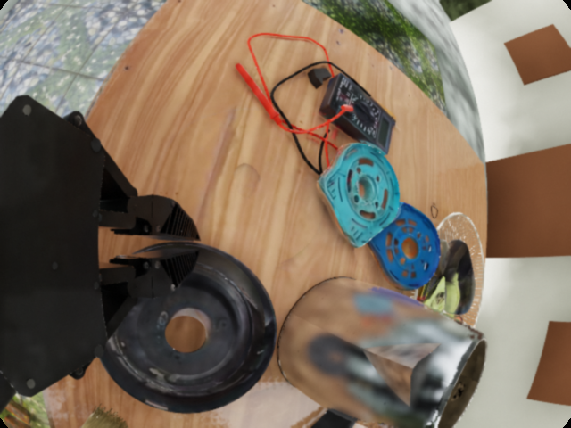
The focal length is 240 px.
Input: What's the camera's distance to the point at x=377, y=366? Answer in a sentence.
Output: Measured from the camera, the point at x=377, y=366 is 5.5 inches away.
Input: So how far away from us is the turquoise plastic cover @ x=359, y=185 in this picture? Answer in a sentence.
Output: From where the picture was taken, the turquoise plastic cover @ x=359, y=185 is about 11.9 inches away.
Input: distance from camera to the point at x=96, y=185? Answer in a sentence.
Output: From the look of it, the point at x=96, y=185 is 2.5 inches from the camera.
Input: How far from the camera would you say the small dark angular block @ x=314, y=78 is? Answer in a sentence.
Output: The small dark angular block @ x=314, y=78 lies at roughly 11.1 inches from the camera.
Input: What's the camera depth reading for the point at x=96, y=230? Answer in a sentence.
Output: From the viewpoint of this photo, the point at x=96, y=230 is 2.5 inches away.
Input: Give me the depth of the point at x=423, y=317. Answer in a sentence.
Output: In this image, the depth of the point at x=423, y=317 is roughly 6.3 inches.
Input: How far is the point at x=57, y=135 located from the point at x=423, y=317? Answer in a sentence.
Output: The vector from the point at x=57, y=135 to the point at x=423, y=317 has a length of 9.3 inches.
